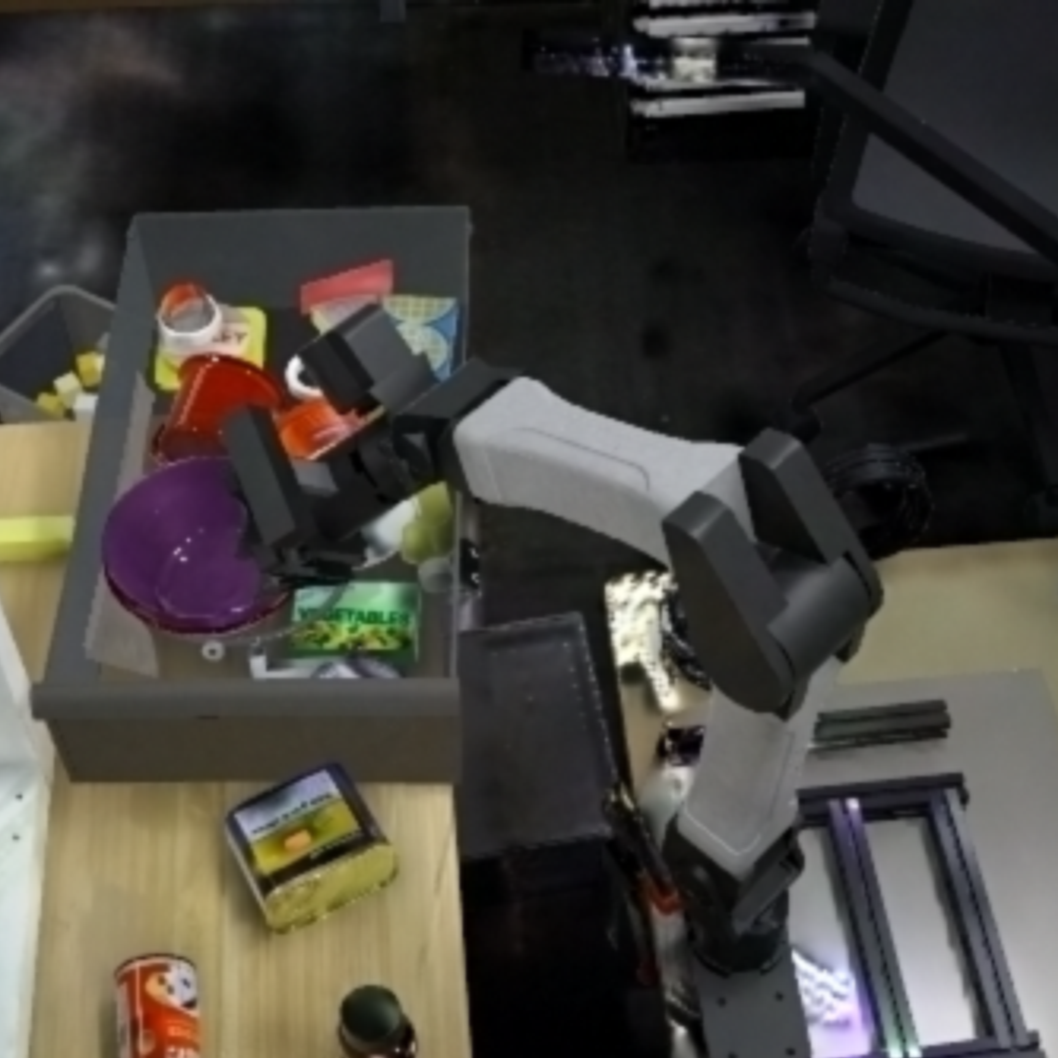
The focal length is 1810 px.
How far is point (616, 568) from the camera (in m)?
2.532
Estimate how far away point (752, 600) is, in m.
0.945
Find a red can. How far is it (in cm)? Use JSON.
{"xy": [150, 1050], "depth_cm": 116.1}
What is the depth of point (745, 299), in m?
2.847
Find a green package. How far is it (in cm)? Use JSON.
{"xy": [394, 606], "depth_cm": 139.8}
